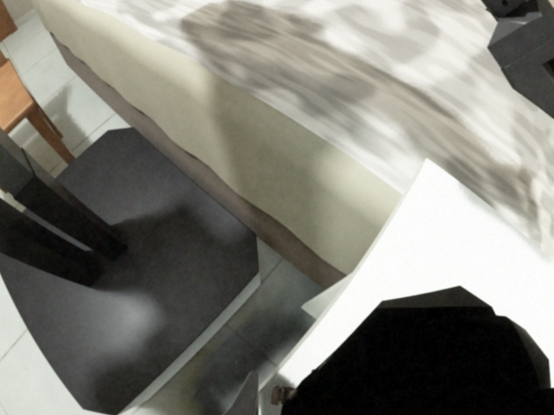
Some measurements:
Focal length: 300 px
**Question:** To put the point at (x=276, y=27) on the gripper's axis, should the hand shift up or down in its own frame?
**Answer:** up

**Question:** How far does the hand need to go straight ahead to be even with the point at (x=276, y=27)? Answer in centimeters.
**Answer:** around 34.9 centimeters

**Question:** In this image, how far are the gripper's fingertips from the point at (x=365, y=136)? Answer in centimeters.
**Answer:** around 26.8 centimeters

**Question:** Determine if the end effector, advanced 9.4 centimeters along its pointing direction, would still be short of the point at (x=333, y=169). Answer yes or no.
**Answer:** yes

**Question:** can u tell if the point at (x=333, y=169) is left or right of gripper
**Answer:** right

